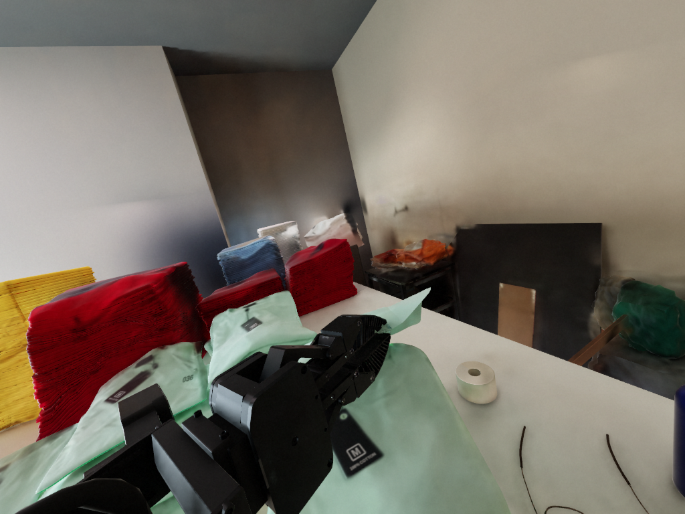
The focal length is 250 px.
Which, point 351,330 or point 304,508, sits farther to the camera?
point 304,508

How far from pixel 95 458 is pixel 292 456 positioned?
66.6cm

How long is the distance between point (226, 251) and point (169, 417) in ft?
4.972

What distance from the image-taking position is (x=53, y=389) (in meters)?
0.726

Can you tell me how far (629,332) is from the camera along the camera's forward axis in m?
1.102

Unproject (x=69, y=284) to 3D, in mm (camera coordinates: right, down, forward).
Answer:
(-1168, 119, 1070)

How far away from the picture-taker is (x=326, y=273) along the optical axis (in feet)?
4.369

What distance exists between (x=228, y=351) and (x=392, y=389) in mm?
420

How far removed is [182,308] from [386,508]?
92.6 centimetres

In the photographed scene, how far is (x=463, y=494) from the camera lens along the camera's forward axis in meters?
0.289

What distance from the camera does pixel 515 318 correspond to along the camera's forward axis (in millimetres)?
1634

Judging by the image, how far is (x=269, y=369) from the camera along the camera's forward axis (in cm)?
17.3

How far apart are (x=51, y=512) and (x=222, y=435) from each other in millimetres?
58

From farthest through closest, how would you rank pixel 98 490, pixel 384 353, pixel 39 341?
pixel 39 341
pixel 384 353
pixel 98 490

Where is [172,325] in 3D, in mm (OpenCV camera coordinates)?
(-583, 236, 859)

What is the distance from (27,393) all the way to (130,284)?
0.616m

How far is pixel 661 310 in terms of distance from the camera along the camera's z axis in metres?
1.026

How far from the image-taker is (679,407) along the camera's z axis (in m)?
0.327

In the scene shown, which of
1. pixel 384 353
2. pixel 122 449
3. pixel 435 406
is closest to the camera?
pixel 122 449

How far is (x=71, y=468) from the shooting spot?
0.476 metres

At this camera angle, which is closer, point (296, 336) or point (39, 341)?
point (296, 336)

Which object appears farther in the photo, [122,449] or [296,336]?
[296,336]

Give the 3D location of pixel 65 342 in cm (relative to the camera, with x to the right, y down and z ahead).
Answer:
(-80.9, 25.0, 73.1)
